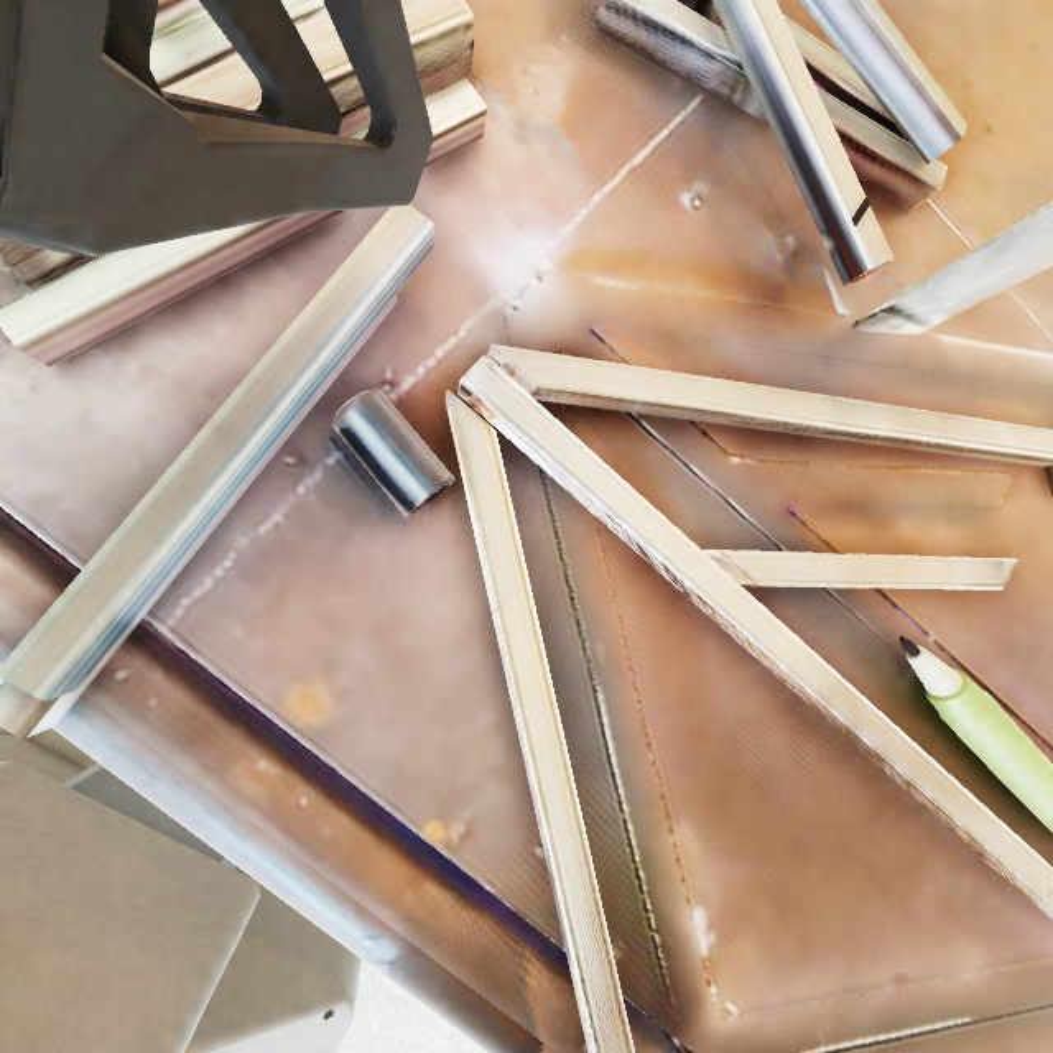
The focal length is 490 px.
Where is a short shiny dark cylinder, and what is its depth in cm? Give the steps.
Location: (361, 426)
Endpoints: (350, 398), (432, 501)
Apparent size = sqrt((432 - 350)^2 + (501 - 398)^2) = 132 px
Real size ≈ 3.8 cm
Depth = focal length * real size / apparent size = 490 * 3.8 / 132 = 14.1 cm
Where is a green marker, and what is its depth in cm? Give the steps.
Location: (1034, 787)
Endpoints: (967, 743), (1003, 709)
Apparent size = sqrt((1003 - 967)^2 + (743 - 709)^2) = 50 px
Real size ≈ 1.7 cm
Depth = focal length * real size / apparent size = 490 * 1.7 / 50 = 16.7 cm
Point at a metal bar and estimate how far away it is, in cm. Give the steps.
Location: (357, 298)
Endpoints: (26, 692), (429, 218)
Apparent size = sqrt((429 - 26)^2 + (692 - 218)^2) = 622 px
Real size ≈ 15.1 cm
Depth = focal length * real size / apparent size = 490 * 15.1 / 622 = 11.9 cm
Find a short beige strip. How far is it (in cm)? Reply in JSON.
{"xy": [843, 571], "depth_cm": 17.1}
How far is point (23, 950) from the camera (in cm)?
19.4
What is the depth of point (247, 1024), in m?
0.417
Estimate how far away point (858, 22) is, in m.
0.174
